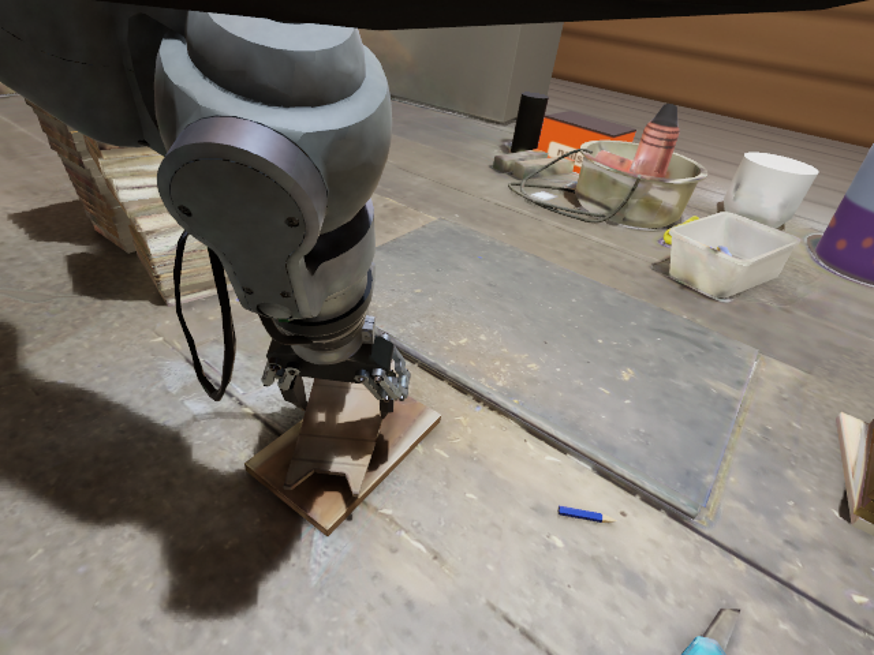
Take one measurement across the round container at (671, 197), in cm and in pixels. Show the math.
Actual size ≈ 22.4 cm
Opposite edges: (580, 171), (689, 198)
Apparent size = √((689 − 580)² + (198 − 171)²) = 112 px
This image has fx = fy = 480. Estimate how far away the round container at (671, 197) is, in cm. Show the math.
Distance from the camera = focal length × actual size / apparent size = 480 × 22.4 / 112 = 96.0 cm
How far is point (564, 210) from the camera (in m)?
1.03
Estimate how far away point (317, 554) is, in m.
0.38
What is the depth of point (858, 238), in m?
0.87
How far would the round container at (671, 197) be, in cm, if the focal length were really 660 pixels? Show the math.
Distance from the camera = focal length × actual size / apparent size = 660 × 22.4 / 112 = 132.0 cm
